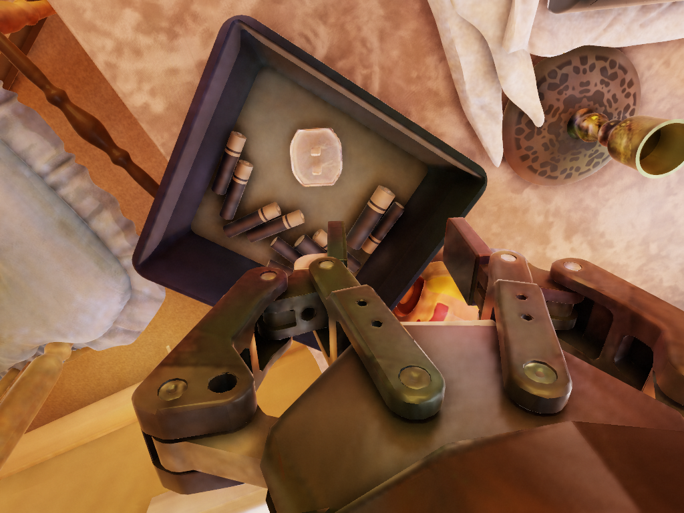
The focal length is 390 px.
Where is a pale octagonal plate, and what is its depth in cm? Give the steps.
Position in the image: (320, 155)
Opposite edges: (314, 127), (317, 185)
Size in pixels = √((317 - 314)² + (185 - 127)²) = 58 px
True size ≈ 4.0 cm
Depth = focal length × true size / size in pixels = 390 × 4.0 / 58 = 26.9 cm
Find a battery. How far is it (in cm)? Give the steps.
Position in the image: (241, 178)
Opposite edges: (224, 219), (246, 161)
Size in pixels = √((246 - 224)² + (219 - 161)²) = 62 px
True size ≈ 4.5 cm
Depth = focal length × true size / size in pixels = 390 × 4.5 / 62 = 28.3 cm
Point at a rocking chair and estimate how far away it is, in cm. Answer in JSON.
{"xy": [12, 50], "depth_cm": 51.5}
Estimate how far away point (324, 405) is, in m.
0.077
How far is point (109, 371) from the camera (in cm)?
111.1
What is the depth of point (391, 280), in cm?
28.4
